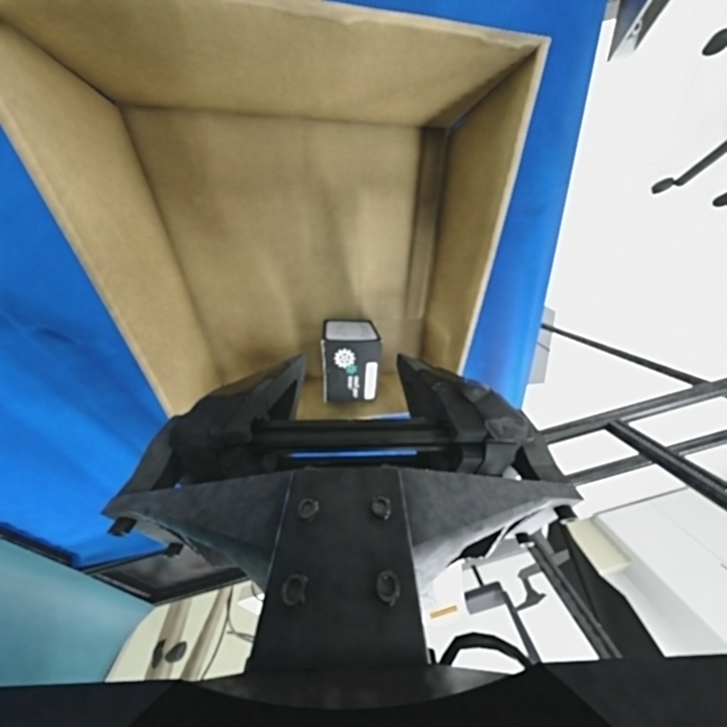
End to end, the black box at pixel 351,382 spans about 7.8 cm.
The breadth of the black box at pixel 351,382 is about 4.5 cm.
